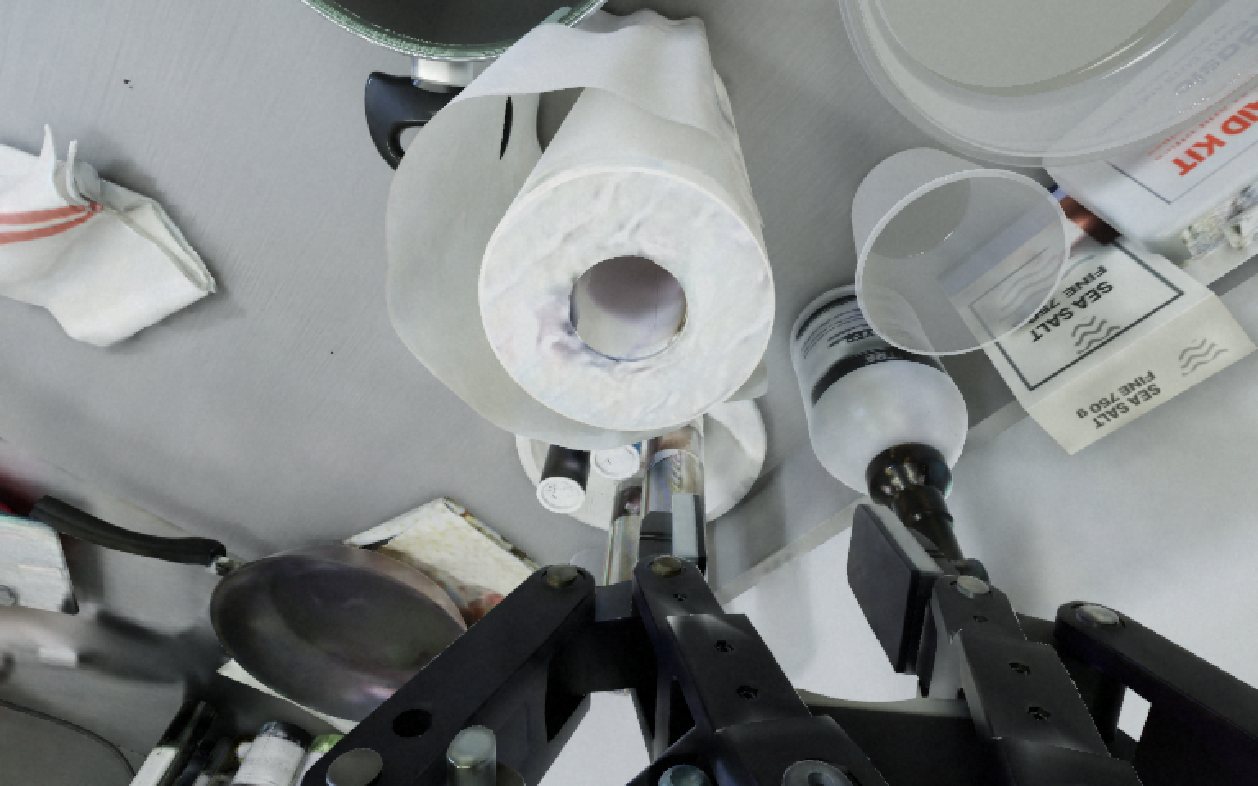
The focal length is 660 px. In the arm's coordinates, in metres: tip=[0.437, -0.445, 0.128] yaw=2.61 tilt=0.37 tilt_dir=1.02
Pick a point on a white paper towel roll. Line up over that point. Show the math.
White paper towel roll: pixel (551, 321)
Spot straight below the gripper: (746, 344)
Error right in the image ≈ -0.070 m
Error up in the image ≈ 0.004 m
Image right, in the arm's axes = (cos(yaw), sin(yaw)) = (cos(2.61), sin(2.61)) = (-0.862, 0.507)
Image up, in the arm's axes = (-sin(yaw), cos(yaw)) = (-0.507, -0.862)
Move = error right * image right + error up * image up = -0.070 * (-0.862, 0.507) + 0.004 * (-0.507, -0.862) = (0.058, -0.039) m
New position = tip + move = (0.437, -0.445) + (0.058, -0.039) = (0.495, -0.484) m
Distance to move = sqrt(0.058^2 + (-0.039)^2) = 0.070 m
Lined up before moving (within 0.02 m)? 0.070 >= 0.02, so no
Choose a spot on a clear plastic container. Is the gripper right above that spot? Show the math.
Clear plastic container: pixel (932, 215)
Spot straight below the gripper: (746, 344)
Error right in the image ≈ 0.161 m
Error up in the image ≈ -0.047 m, after correcting for the viewing angle (in raw pixels, the point is above the landing spot)
Image right, in the arm's axes = (cos(yaw), sin(yaw)) = (cos(2.61), sin(2.61)) = (-0.862, 0.507)
Image up, in the arm's axes = (-sin(yaw), cos(yaw)) = (-0.507, -0.862)
Move = error right * image right + error up * image up = 0.161 * (-0.862, 0.507) + (-0.047) * (-0.507, -0.862) = (-0.115, 0.122) m
New position = tip + move = (0.437, -0.445) + (-0.115, 0.122) = (0.322, -0.323) m
Distance to move = sqrt((-0.115)^2 + 0.122^2) = 0.168 m
Lined up (within 0.02 m)? 0.168 >= 0.02, so no
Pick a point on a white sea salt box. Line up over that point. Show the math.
White sea salt box: pixel (1085, 354)
Spot straight below the gripper: (746, 344)
Error right in the image ≈ 0.201 m
Error up in the image ≈ -0.064 m
Image right, in the arm's axes = (cos(yaw), sin(yaw)) = (cos(2.61), sin(2.61)) = (-0.862, 0.507)
Image up, in the arm's axes = (-sin(yaw), cos(yaw)) = (-0.507, -0.862)
Move = error right * image right + error up * image up = 0.201 * (-0.862, 0.507) + (-0.064) * (-0.507, -0.862) = (-0.141, 0.157) m
New position = tip + move = (0.437, -0.445) + (-0.141, 0.157) = (0.296, -0.288) m
Distance to move = sqrt((-0.141)^2 + 0.157^2) = 0.211 m
Lined up before moving (within 0.02 m)? 0.211 >= 0.02, so no
